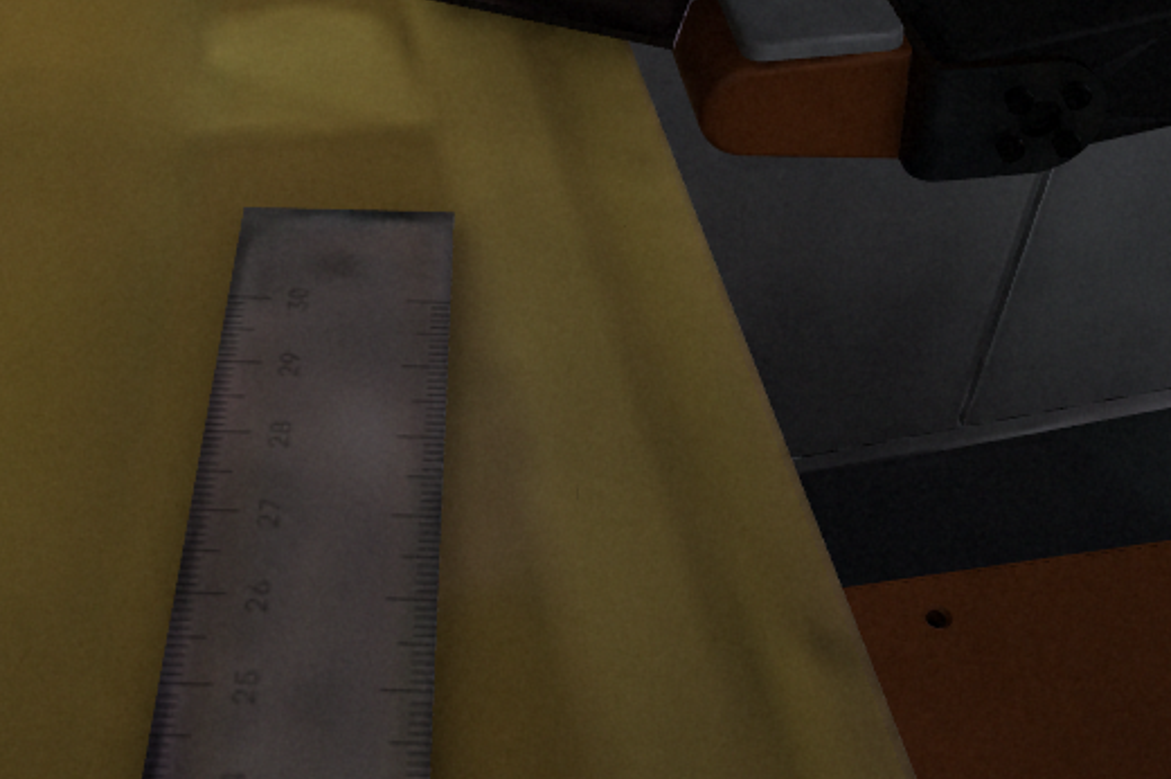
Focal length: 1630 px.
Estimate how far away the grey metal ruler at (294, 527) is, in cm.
16.6
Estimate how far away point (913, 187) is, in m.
0.96
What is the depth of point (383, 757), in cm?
14.8
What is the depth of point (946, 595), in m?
0.72
